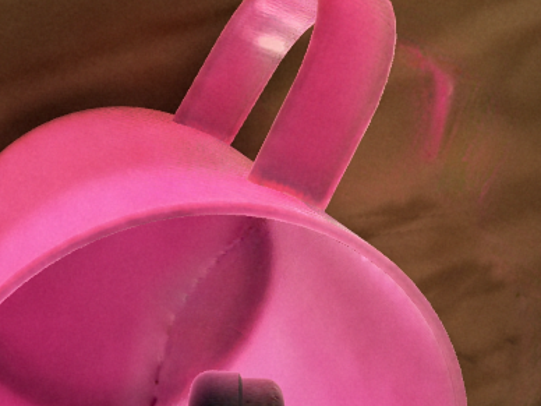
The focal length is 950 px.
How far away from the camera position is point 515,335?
0.262 metres

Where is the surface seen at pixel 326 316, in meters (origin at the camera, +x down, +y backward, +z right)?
(0.023, -0.196, 0.011)

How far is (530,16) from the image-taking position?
0.238m

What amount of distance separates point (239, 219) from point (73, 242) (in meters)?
0.107

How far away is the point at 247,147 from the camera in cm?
22.6

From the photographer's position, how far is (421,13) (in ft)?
0.752

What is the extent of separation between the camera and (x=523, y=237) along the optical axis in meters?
0.255

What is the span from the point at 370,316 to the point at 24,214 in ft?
0.212

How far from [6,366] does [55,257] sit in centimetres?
10.8

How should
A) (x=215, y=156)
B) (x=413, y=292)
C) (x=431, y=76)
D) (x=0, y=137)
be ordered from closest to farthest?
(x=413, y=292) → (x=215, y=156) → (x=0, y=137) → (x=431, y=76)

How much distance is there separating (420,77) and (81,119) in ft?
0.280

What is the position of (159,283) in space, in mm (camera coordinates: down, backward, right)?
(19, -225, -26)

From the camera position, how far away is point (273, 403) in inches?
4.30

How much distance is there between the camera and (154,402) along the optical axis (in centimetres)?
23.1

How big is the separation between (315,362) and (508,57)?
0.093m

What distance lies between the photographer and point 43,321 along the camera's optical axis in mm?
219

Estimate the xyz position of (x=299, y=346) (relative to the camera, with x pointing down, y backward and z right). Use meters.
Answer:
(0.031, -0.208, 0.006)

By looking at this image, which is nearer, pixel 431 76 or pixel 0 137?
pixel 0 137

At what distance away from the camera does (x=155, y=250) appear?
22.2 cm

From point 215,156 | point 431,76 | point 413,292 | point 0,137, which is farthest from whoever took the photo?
point 431,76

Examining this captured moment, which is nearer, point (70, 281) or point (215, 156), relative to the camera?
point (215, 156)

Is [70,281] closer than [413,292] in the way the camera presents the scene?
No

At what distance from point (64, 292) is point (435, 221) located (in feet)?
0.310
